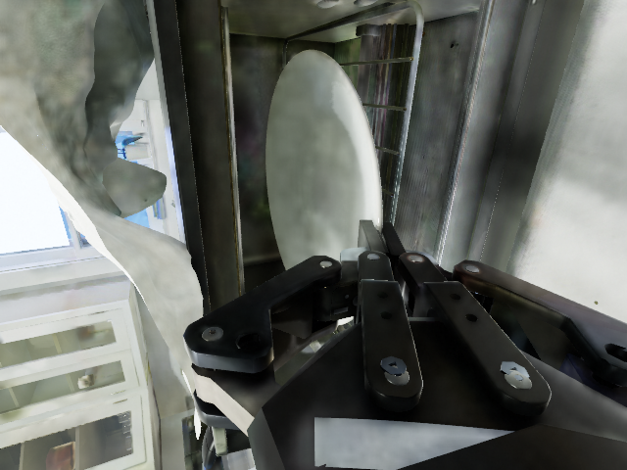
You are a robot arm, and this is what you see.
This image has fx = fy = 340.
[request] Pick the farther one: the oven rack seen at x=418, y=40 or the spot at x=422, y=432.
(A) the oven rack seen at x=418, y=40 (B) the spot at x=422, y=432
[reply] (A)
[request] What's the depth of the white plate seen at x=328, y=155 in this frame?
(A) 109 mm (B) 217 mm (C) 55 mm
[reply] (B)
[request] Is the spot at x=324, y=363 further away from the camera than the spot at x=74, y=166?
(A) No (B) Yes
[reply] (A)
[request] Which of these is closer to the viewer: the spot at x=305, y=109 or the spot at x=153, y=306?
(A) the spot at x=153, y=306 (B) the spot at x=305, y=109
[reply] (A)
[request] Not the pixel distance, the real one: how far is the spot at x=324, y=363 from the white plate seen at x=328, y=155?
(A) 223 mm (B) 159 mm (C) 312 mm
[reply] (B)
